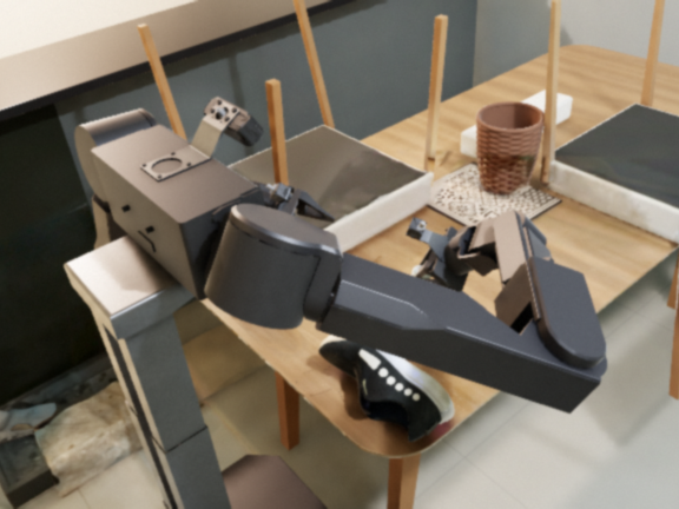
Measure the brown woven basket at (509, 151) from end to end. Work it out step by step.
Actual size ≈ 23.4 cm
Endpoints: (510, 101), (510, 194)
Size in pixels = 194 − 101 = 93 px
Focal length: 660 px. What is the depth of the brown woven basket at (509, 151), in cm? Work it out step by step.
Distance from the camera = focal length × actual size / size in pixels = 660 × 23.4 / 93 = 166.1 cm
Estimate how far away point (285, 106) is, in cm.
251.7
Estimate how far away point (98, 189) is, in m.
1.021
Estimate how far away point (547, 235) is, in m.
1.529
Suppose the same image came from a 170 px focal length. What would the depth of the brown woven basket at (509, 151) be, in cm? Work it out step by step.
Distance from the camera = focal length × actual size / size in pixels = 170 × 23.4 / 93 = 42.8 cm
